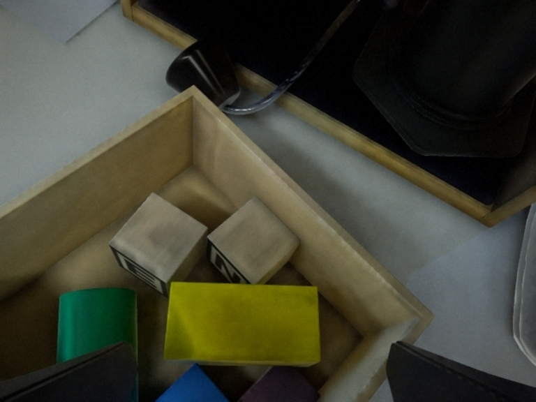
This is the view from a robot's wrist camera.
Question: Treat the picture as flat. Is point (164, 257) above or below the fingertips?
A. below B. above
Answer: B

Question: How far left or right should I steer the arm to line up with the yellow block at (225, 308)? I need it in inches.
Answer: Left 0.6 in

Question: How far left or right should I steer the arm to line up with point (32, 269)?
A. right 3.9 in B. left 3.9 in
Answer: B

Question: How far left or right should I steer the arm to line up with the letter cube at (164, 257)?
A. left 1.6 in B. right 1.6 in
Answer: A

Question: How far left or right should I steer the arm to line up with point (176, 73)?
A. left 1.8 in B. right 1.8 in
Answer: A

